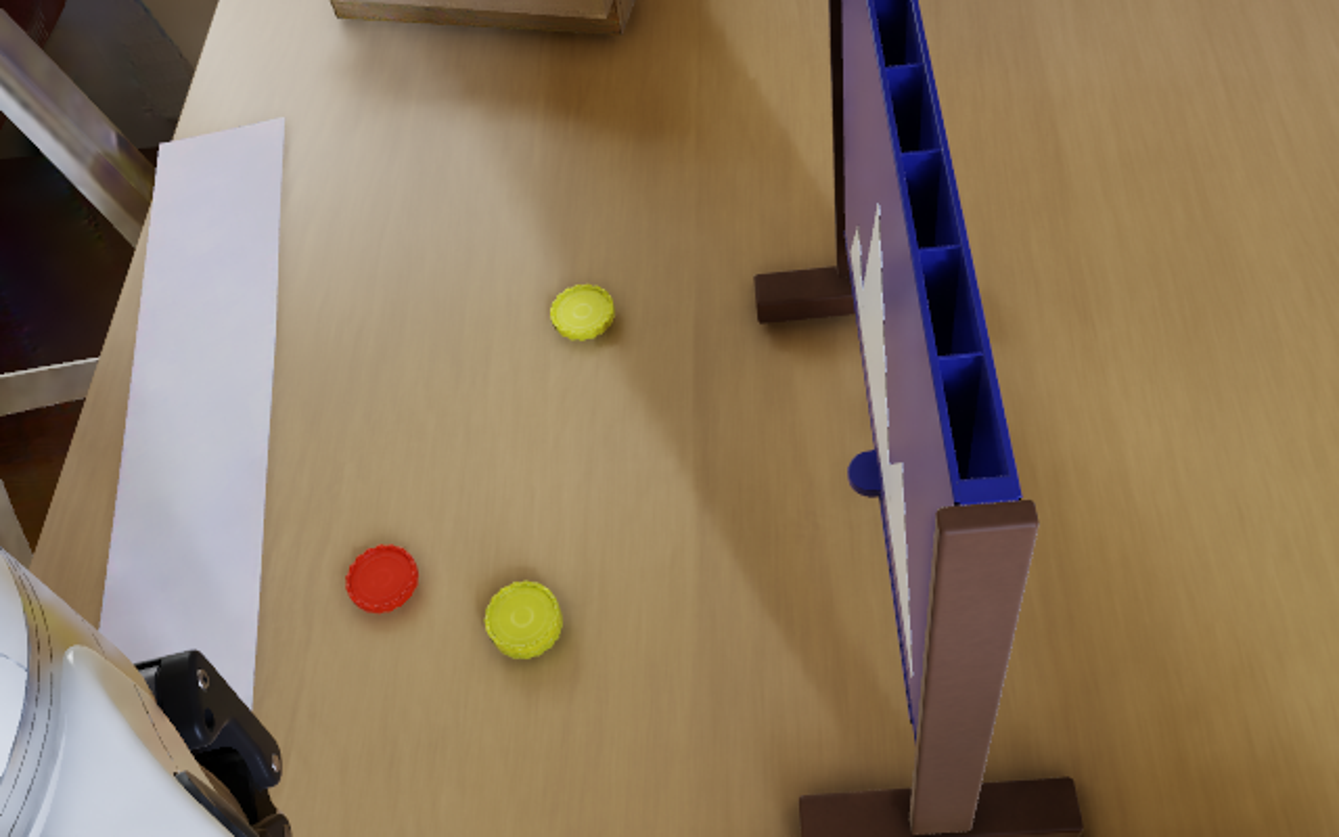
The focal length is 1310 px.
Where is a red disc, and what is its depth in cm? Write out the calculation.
Location: (371, 570)
Edge pixels: (349, 595), (413, 563)
Span in the image = √((413 − 349)² + (595 − 563)²) = 72 px
Physical span ≈ 3.1 cm
Distance = focal length × physical span ÷ span in the image = 1310 × 3.1 ÷ 72 = 56.4 cm
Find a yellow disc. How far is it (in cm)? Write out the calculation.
Location: (578, 302)
Edge pixels: (550, 312), (614, 312)
Span in the image = 614 − 550 = 64 px
Physical span ≈ 3.3 cm
Distance = focal length × physical span ÷ span in the image = 1310 × 3.3 ÷ 64 = 67.5 cm
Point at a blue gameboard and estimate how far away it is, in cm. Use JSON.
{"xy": [881, 155], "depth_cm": 39.2}
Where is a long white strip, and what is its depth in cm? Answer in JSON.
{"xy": [224, 229], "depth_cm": 71.9}
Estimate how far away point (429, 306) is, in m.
0.672
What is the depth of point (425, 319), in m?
0.667
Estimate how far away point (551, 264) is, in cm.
67.7
